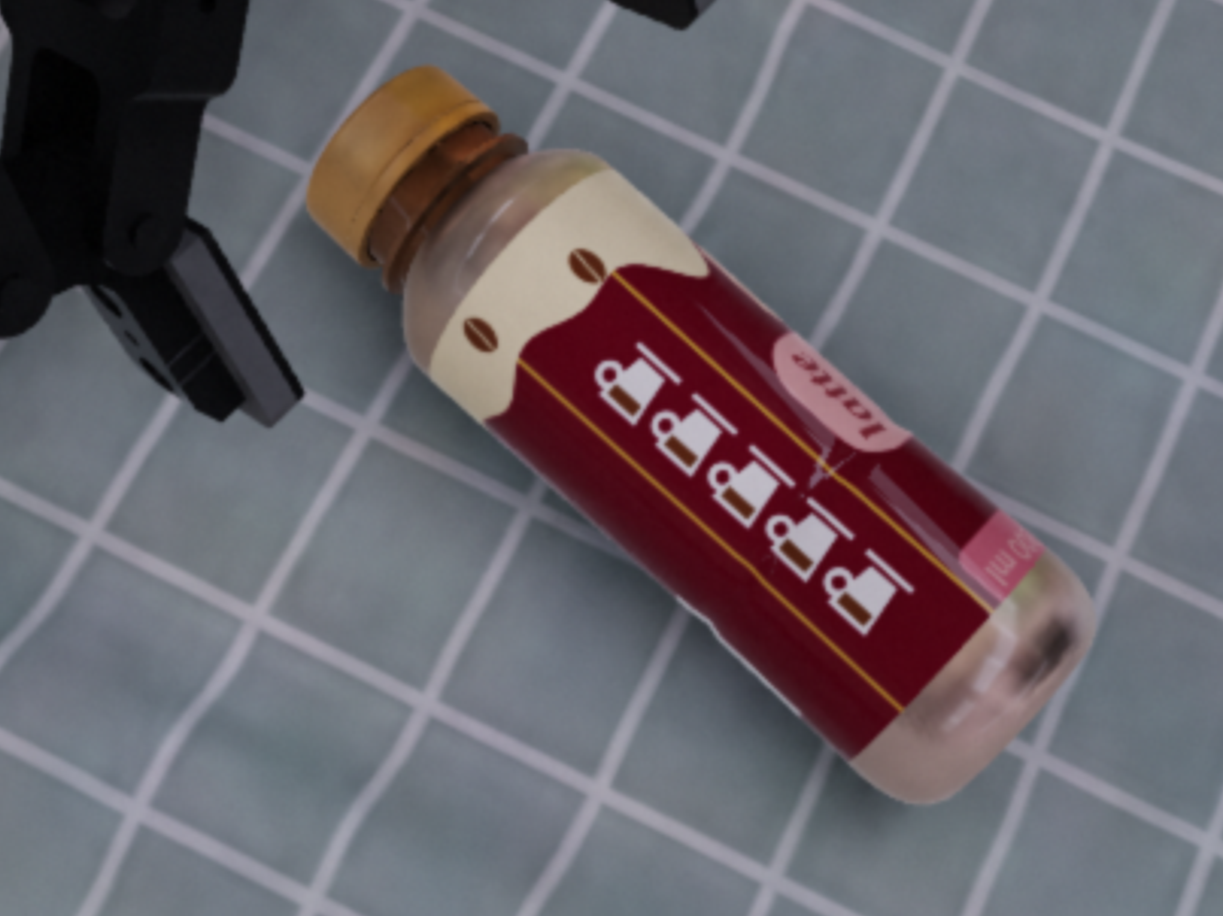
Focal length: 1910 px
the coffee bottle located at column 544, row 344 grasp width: 53 millimetres.
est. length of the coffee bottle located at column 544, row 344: 155 millimetres.
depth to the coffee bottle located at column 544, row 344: 353 millimetres.
